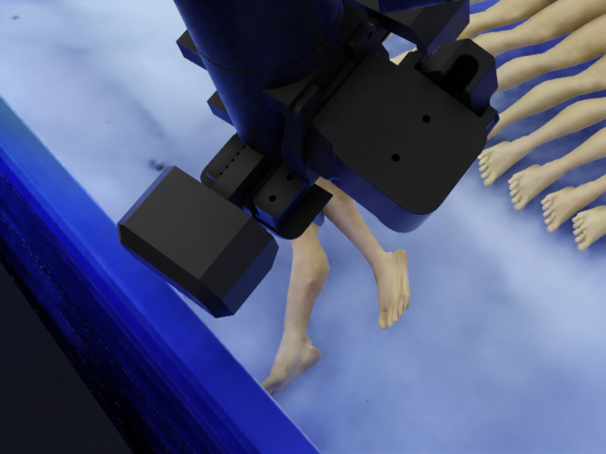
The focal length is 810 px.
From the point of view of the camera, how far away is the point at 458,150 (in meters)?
0.304

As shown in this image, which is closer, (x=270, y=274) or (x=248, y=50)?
(x=248, y=50)

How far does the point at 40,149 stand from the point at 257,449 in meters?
0.196

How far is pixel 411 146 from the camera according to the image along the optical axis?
0.993ft

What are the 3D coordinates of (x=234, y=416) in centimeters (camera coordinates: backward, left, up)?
(-32.9, 2.8, -7.7)

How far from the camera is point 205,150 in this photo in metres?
0.531

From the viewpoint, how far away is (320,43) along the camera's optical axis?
28.5cm

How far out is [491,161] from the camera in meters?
0.503

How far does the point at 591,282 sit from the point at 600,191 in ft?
0.188

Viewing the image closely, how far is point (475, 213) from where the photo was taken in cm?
49.6

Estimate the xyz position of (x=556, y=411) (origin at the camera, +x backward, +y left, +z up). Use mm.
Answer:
(-420, -132, -96)

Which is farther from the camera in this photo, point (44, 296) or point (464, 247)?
point (44, 296)

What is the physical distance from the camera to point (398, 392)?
16.87 inches

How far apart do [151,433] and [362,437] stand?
34.3 cm

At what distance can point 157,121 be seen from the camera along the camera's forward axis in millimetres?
547

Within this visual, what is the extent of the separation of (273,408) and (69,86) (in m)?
0.332

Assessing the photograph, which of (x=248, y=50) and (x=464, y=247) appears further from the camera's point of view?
(x=464, y=247)
